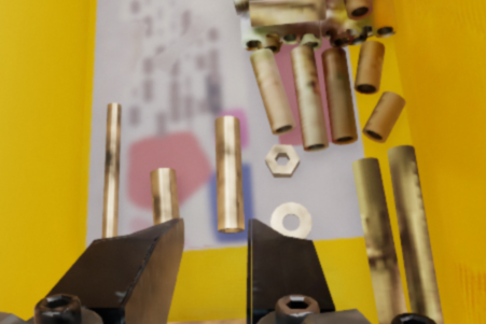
> Estimate how far the metal sleeve at (302, 81) sits to the left or right of the gripper tips. Tell me briefly.
Approximately 2.6 cm to the right.
> left or right of the gripper, the short gold collar at (161, 180)? Tell me briefly.
Left, that's it.
> Along the line the hand is pointing, how far ahead of the fingertips does the short gold collar at (161, 180) lie? Tell me briefly.
Close to 3.2 cm.
> What planar nudge makes the fingers point straight at the spot at pixel (321, 169)? Answer in a sentence.
It needs 3.2 cm to the right and 0.7 cm up.
> lateral delta fingertips to the gold sleeve at (230, 212)
Answer in a sentence.
I'd say 0.2 cm to the right.
